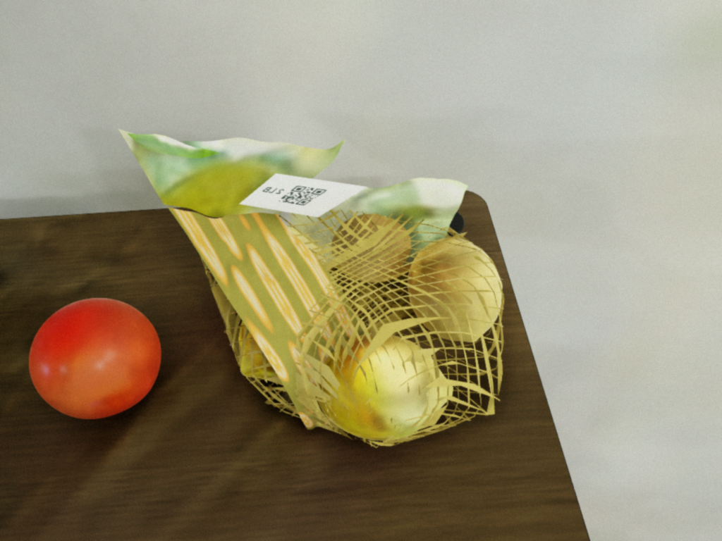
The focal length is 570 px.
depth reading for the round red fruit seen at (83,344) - 26.4 cm
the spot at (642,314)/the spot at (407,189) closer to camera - the spot at (407,189)
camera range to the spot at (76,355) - 26.2 cm
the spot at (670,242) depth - 61.7 cm
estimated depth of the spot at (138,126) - 48.6 cm
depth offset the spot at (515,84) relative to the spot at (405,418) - 21.9 cm
